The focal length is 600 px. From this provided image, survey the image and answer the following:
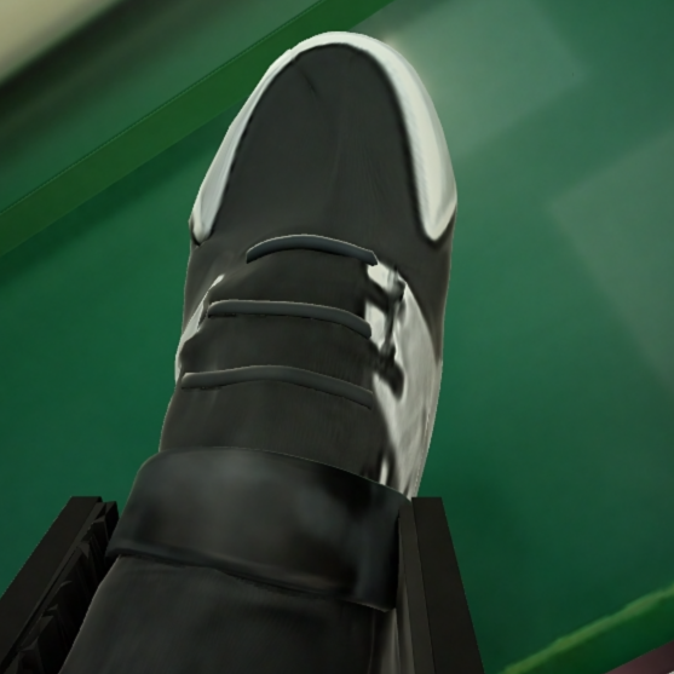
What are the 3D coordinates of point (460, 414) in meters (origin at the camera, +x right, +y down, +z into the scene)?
(0.080, 0.050, 0.386)

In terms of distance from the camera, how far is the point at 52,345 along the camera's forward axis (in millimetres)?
454

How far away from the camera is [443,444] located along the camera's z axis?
386 mm

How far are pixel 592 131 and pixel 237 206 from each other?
30.8cm

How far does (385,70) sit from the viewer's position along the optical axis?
16.0 cm

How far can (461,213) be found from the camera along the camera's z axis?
399 mm

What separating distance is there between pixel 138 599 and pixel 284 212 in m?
0.097

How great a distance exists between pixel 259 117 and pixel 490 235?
0.256m

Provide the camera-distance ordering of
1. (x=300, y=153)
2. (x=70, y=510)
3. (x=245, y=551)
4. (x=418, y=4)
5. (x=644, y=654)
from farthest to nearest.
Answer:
1. (x=418, y=4)
2. (x=644, y=654)
3. (x=300, y=153)
4. (x=70, y=510)
5. (x=245, y=551)

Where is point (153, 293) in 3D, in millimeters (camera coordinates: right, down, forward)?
(-135, -32, 441)

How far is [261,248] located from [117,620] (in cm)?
8.6

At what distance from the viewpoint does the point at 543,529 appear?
1.206 ft

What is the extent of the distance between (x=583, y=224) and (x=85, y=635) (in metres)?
0.367

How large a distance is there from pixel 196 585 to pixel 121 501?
36.2 cm

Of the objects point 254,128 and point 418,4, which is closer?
point 254,128

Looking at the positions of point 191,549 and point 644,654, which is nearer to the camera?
point 191,549

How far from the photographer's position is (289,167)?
16.3cm

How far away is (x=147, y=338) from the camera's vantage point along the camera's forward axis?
1.438ft

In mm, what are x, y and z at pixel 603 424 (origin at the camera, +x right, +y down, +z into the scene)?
(166, 54, 367)

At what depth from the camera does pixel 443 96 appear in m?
0.410

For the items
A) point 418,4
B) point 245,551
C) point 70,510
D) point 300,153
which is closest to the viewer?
point 245,551

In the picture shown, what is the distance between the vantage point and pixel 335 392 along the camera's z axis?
0.125 meters

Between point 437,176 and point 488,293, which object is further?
point 488,293
